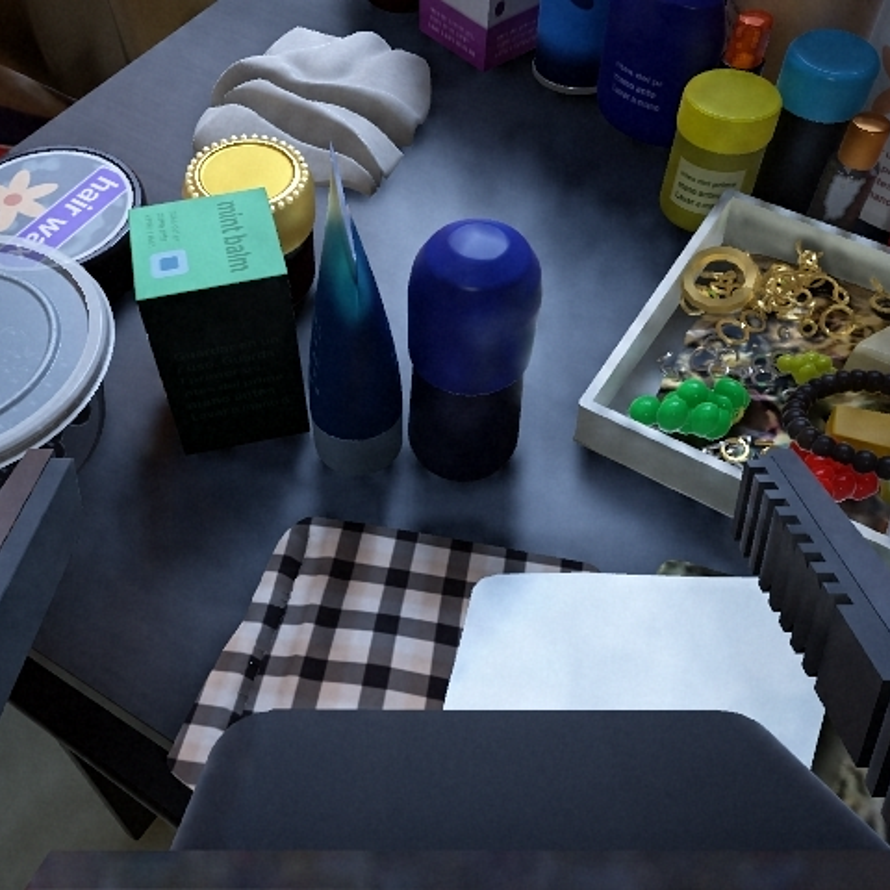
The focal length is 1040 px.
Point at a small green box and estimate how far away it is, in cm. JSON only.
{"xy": [203, 340], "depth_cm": 35.3}
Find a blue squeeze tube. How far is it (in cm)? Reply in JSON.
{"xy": [342, 343], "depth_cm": 32.6}
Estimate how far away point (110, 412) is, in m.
0.41
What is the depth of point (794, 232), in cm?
42.8
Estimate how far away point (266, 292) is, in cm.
34.2
